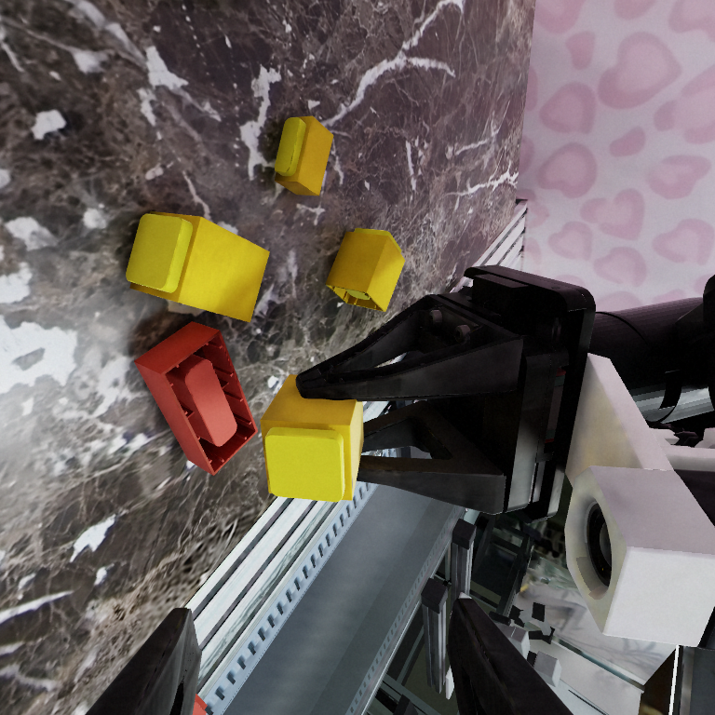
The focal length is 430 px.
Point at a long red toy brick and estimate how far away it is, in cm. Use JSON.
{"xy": [180, 386], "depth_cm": 18.5}
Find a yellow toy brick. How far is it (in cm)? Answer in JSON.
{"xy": [295, 449], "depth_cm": 14.5}
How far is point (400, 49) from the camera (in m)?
0.278
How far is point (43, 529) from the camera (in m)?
0.168
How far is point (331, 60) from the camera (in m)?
0.230
